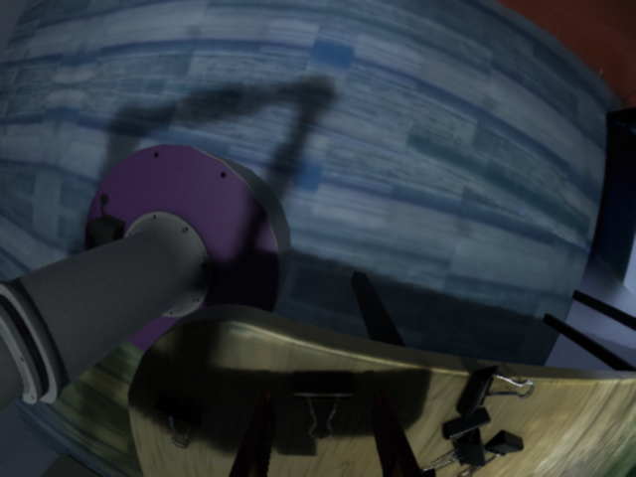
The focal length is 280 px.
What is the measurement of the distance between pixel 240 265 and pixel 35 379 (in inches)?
17.92

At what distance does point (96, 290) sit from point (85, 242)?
0.448 metres

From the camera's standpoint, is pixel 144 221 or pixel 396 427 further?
pixel 144 221

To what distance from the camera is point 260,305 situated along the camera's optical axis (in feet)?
1.970

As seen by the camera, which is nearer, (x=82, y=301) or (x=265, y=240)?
(x=82, y=301)

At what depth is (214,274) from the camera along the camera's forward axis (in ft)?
1.935

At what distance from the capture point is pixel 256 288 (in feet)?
1.949

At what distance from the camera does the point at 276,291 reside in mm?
595

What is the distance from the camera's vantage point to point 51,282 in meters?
0.228

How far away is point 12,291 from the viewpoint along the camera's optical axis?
16.9cm

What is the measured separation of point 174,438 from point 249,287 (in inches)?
17.17

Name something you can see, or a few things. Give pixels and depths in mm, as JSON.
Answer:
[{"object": "binder clip", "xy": [321, 383], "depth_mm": 141}]

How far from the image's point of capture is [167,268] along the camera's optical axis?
468 millimetres

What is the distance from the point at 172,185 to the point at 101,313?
35.2 centimetres

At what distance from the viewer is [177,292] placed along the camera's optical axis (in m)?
0.502

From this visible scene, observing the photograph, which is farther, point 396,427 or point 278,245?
point 278,245

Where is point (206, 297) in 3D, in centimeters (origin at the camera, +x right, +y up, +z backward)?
(-25.5, -13.5, -59.9)

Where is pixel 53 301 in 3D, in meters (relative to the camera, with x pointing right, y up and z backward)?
(-0.303, -0.072, -0.215)
